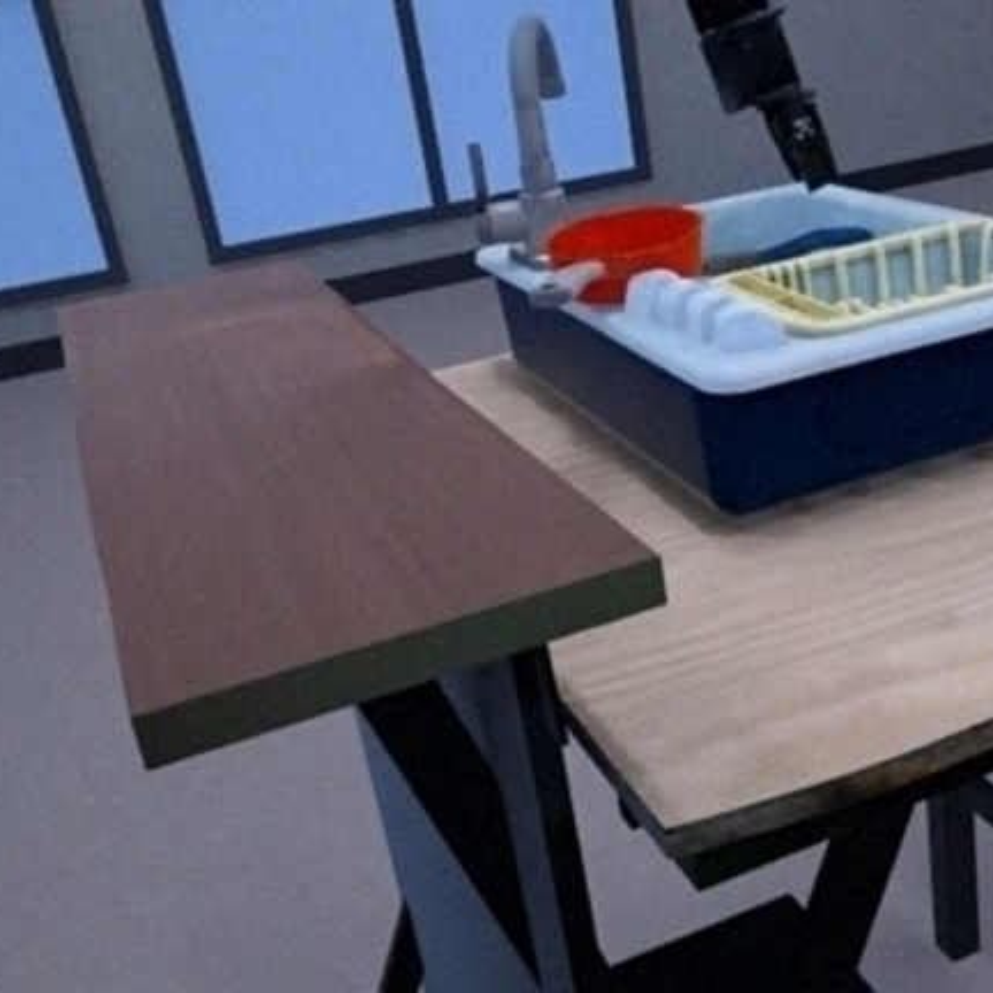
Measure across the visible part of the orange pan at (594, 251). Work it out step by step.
Real size ≈ 8.5 cm
Opposite edges: (549, 260), (703, 250)
Apparent size = √((703 − 549)² + (260 − 250)²) = 154 px
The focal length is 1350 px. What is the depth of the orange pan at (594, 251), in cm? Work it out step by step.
Depth = focal length × real size / apparent size = 1350 × 8.5 / 154 = 74.5 cm
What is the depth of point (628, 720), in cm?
49.9
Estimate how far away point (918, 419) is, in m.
0.660
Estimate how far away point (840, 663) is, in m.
0.519
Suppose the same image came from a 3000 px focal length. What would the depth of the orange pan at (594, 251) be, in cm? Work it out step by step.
Depth = focal length × real size / apparent size = 3000 × 8.5 / 154 = 165.6 cm
